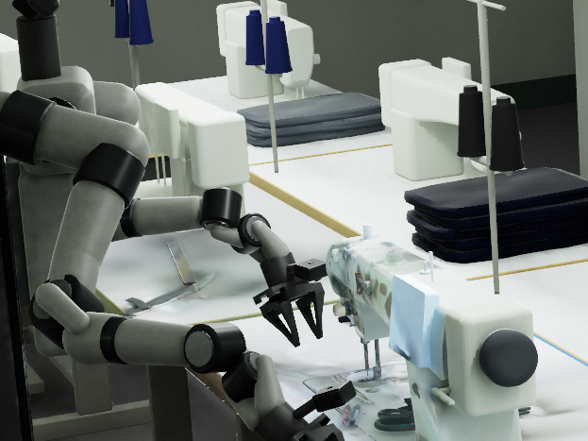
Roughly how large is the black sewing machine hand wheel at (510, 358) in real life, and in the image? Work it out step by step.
Physical size ≈ 8.1 cm
Edge pixels: (487, 335), (529, 378)
Apparent size = √((529 − 487)² + (378 − 335)²) = 60 px
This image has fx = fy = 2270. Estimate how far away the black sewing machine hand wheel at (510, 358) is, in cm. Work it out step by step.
Depth = focal length × physical size / apparent size = 2270 × 8.1 / 60 = 306.4 cm
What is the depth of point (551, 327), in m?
3.804
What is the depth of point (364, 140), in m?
5.431
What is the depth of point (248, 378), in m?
2.884
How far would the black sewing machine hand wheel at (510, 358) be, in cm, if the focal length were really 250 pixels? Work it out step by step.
Depth = focal length × physical size / apparent size = 250 × 8.1 / 60 = 33.8 cm
